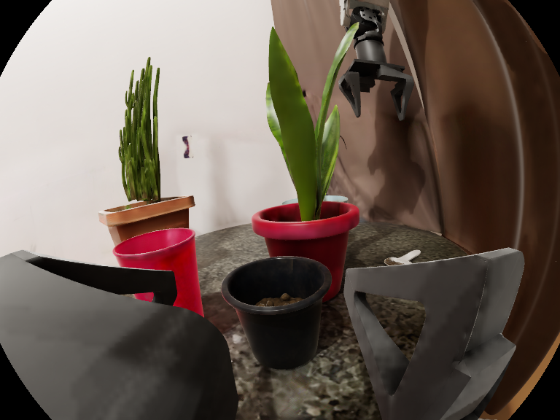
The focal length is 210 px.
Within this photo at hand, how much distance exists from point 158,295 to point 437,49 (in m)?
0.582

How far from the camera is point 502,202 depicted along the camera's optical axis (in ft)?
0.703

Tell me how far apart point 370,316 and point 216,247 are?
515mm

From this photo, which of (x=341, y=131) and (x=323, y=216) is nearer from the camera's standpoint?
(x=323, y=216)

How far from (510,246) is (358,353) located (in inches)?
12.82

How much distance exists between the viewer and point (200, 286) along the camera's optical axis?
34.1cm

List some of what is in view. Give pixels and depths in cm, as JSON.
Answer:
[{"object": "green snake plant", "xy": [310, 175], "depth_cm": 25.1}]

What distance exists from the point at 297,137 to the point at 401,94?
0.288 meters

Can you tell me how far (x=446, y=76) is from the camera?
11.07 inches

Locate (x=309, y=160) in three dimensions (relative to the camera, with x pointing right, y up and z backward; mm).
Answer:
(34, 58, -242)

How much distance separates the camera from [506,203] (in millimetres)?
207

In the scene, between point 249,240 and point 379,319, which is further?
point 249,240

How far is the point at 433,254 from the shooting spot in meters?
0.338

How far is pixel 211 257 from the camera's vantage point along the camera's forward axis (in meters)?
0.475

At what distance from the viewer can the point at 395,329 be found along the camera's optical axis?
0.615ft

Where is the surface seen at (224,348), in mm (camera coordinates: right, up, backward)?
(-7, -16, -21)

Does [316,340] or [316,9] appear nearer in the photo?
[316,340]

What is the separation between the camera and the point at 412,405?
1.24 inches
